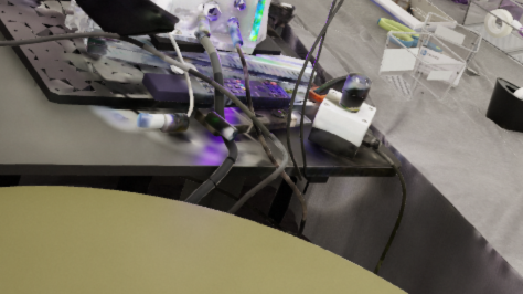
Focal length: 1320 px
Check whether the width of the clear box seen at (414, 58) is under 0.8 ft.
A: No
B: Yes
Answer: B
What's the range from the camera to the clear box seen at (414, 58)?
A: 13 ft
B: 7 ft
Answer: B
